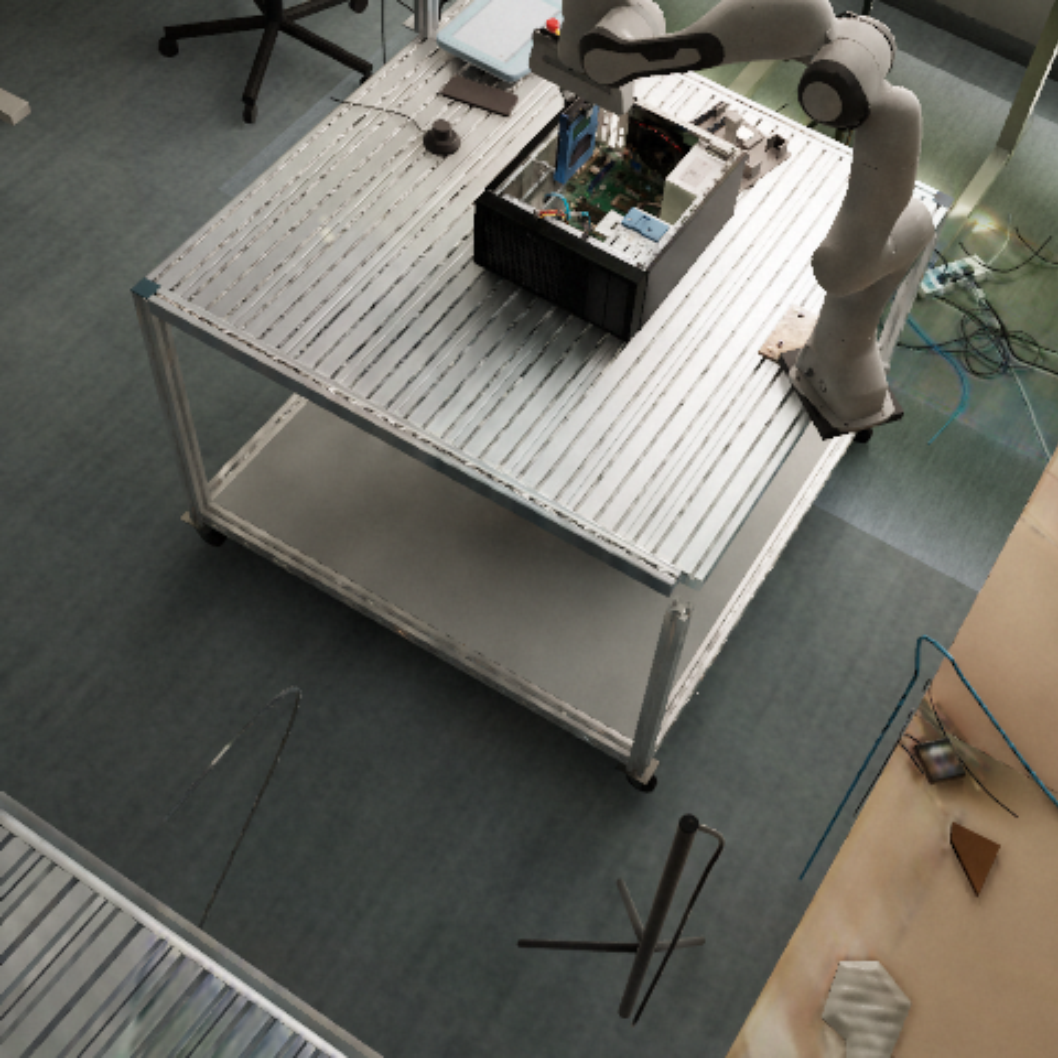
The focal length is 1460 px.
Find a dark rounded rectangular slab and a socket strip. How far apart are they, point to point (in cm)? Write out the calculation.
Dark rounded rectangular slab: at (492, 104), depth ≈ 311.8 cm
Socket strip: at (955, 270), depth ≈ 421.1 cm
Gap across the image ≈ 118.4 cm
Depth gap = 421.1 - 311.8 = 109.3 cm
Total distance = √(gap across the image² + depth gap²) = √(118.4² + 109.3²) = 161.1 cm
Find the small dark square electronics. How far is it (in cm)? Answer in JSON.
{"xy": [933, 759], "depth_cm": 249.0}
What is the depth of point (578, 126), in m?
2.678
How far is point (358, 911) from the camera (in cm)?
301.3
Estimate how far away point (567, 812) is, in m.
3.199
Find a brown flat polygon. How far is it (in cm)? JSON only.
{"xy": [968, 845], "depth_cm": 242.1}
